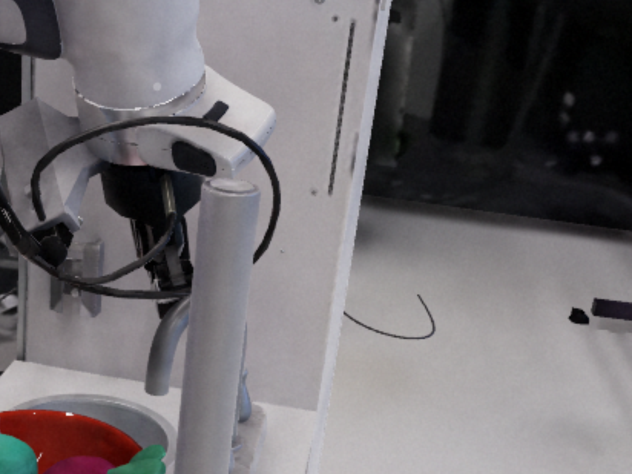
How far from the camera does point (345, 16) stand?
948mm

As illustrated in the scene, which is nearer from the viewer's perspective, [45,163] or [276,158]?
[45,163]

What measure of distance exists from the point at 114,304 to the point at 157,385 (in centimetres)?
21.5

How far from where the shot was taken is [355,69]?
0.96 metres

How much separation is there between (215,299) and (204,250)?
22mm

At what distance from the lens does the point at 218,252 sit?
0.47 meters

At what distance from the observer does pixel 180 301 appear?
0.86 m

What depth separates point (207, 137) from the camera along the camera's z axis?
71.2cm

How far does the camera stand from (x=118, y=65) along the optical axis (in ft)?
2.25

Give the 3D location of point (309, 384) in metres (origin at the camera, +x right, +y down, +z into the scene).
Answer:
(-0.007, 0.138, 1.053)

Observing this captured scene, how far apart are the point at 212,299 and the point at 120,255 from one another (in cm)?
57.3

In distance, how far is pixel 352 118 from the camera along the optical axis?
974 millimetres

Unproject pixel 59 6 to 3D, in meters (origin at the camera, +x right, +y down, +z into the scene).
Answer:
(-0.156, -0.140, 0.678)

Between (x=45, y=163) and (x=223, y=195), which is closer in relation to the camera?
(x=223, y=195)

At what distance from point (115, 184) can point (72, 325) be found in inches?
13.18

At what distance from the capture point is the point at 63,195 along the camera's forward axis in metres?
0.71
